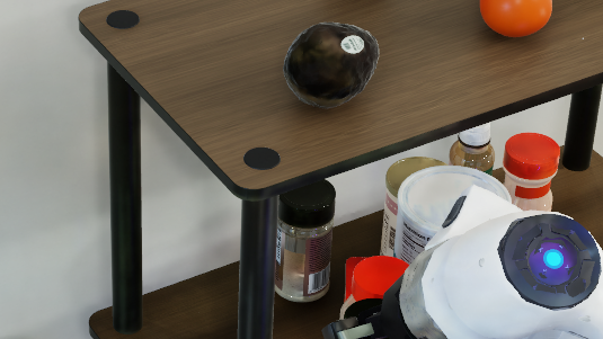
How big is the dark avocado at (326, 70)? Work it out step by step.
Actual span ≈ 7.0 cm
Edge pixels: (313, 105), (346, 23)
Apparent span = √((346 − 313)² + (105 − 23)²) = 88 px
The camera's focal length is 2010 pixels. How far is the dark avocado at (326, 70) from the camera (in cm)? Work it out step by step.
Distance = focal length × actual span / apparent span = 2010 × 7.0 / 88 = 159.9 cm
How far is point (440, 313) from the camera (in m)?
1.482
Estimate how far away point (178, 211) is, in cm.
209.2
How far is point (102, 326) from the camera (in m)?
1.946
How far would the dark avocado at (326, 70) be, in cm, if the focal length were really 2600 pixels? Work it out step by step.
Distance = focal length × actual span / apparent span = 2600 × 7.0 / 88 = 206.8 cm
